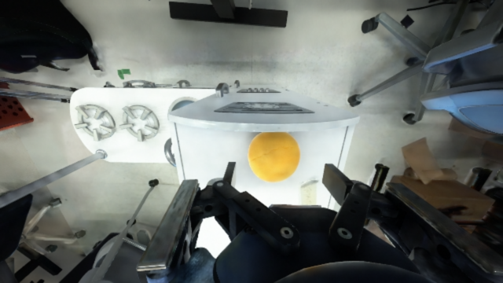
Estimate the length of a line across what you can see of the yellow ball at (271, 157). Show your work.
Real span ≈ 6.0 cm
Endpoints: (248, 157), (300, 157)
Apparent span = 300 − 248 = 52 px
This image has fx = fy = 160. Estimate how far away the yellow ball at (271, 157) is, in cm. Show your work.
Depth = focal length × real span / apparent span = 160 × 6.0 / 52 = 18.5 cm
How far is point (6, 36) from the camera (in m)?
0.696
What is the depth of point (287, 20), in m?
0.858
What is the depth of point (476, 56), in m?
0.480
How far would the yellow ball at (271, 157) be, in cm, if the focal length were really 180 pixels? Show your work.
Depth = focal length × real span / apparent span = 180 × 6.0 / 52 = 20.8 cm
